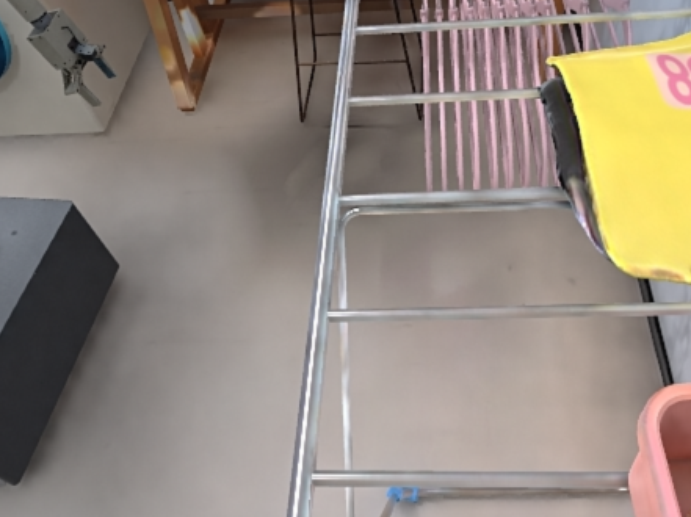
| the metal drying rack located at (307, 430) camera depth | 42 cm. |
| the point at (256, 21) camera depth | 212 cm. |
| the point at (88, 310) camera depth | 144 cm. |
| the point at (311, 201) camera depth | 164 cm. |
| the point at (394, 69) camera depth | 189 cm. |
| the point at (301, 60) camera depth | 197 cm. |
